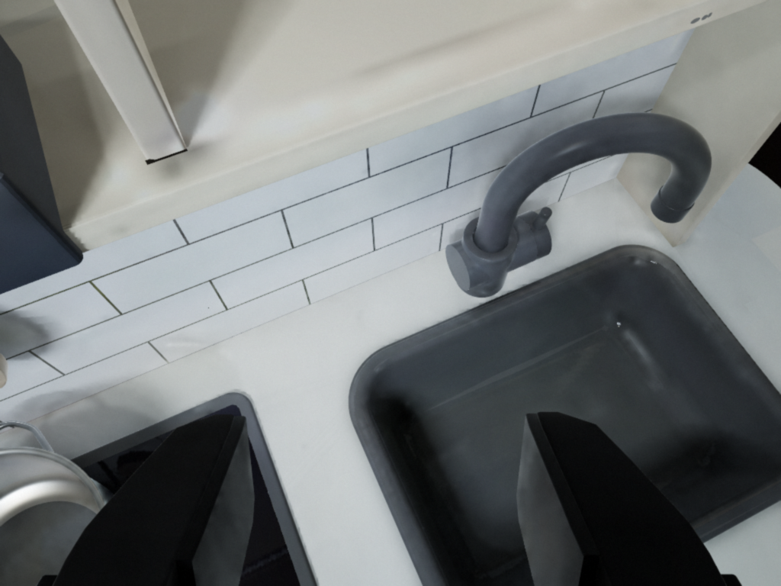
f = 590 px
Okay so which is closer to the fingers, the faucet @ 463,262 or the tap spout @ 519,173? The tap spout.
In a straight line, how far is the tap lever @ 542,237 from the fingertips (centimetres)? Approx. 28.6 cm.
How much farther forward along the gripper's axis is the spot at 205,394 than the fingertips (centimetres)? Approx. 22.0 cm.
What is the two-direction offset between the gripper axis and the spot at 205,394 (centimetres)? Left by 11.6 cm, down by 13.8 cm.
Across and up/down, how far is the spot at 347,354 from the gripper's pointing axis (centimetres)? Left by 2.7 cm, down by 12.0 cm.
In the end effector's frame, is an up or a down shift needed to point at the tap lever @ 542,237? Down.
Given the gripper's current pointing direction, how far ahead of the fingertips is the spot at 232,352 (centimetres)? Approx. 24.2 cm.
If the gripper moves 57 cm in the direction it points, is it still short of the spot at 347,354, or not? No.
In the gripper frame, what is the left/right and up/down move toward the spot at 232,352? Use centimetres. Left by 10.2 cm, down by 12.0 cm.
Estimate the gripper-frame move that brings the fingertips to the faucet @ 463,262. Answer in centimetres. Right by 4.6 cm, down by 5.9 cm, forward by 24.8 cm.
